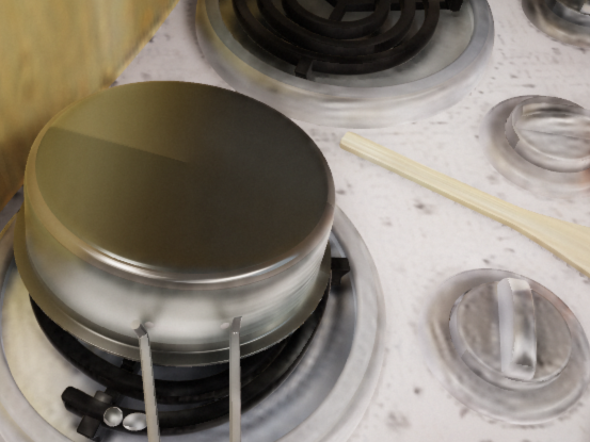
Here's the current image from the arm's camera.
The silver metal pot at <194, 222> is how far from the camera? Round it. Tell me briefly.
Somewhere near 0.19 m.
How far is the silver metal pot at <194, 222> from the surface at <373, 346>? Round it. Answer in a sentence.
I'd say 0.07 m.
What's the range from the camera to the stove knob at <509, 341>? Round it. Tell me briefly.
Somewhere near 0.22 m.
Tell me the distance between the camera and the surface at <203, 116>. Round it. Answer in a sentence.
It's 0.22 m away.
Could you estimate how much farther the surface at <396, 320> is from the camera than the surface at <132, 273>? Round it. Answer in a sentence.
My estimate is 0.07 m.
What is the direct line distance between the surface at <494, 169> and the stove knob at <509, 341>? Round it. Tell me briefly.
Somewhere around 0.09 m.
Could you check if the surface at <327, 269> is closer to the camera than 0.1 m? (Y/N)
N
